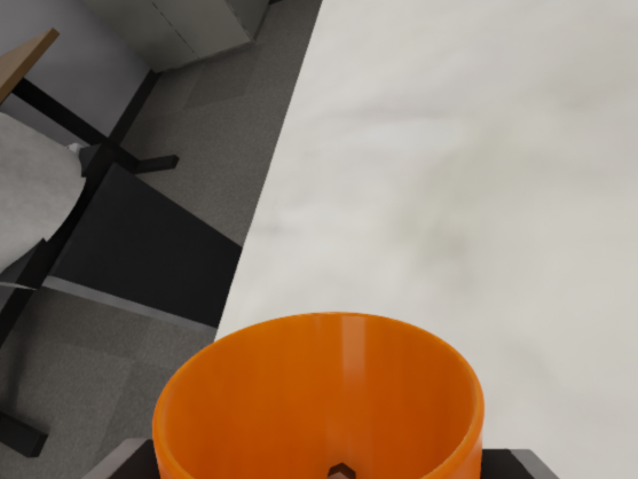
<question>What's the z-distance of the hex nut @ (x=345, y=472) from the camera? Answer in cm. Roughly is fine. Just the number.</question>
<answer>10</answer>
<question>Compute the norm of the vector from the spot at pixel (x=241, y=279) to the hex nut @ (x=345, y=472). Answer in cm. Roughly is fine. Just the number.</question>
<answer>21</answer>
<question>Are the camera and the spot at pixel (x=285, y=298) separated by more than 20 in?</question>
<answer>No.</answer>
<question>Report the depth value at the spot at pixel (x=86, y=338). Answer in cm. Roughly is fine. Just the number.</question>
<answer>149</answer>
